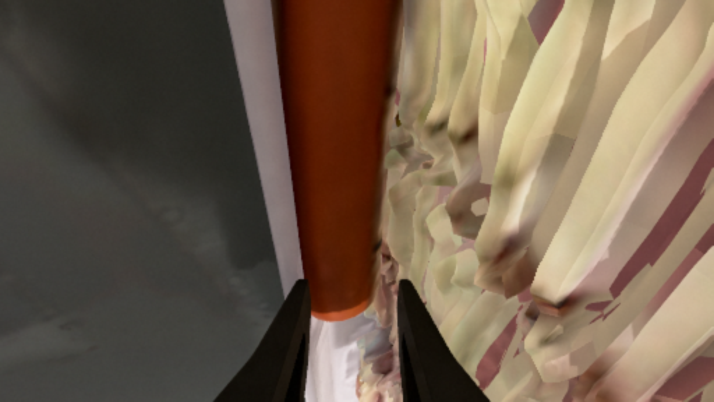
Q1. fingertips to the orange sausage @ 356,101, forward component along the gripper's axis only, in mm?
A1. 7 millimeters

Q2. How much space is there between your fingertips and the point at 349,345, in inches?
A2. 3.7 inches

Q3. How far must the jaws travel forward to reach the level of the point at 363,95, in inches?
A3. 0.3 inches

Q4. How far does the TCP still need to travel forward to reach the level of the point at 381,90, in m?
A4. 0.011 meters

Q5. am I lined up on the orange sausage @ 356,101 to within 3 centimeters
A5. Nope

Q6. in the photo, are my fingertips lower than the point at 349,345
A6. Nope

